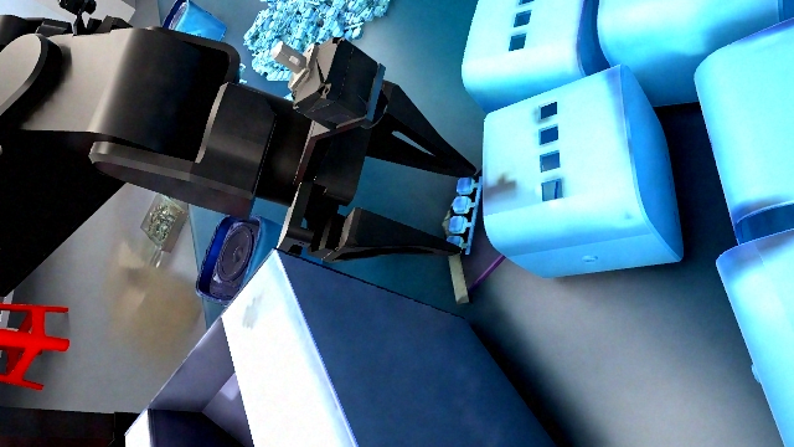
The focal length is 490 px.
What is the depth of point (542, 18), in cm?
23.5
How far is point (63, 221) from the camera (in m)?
0.286
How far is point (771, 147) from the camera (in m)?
0.155
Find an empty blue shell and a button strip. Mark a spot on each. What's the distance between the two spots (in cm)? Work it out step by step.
Empty blue shell: pixel (563, 234), depth ≈ 20.1 cm
Button strip: pixel (467, 203), depth ≈ 30.5 cm
Difference in the image plane ≈ 3.0 cm
Depth difference = 30.5 - 20.1 = 10.4 cm
Straight-line distance = √(difference in the image plane² + depth difference²) = √(3.0² + 10.4²) = 10.8 cm
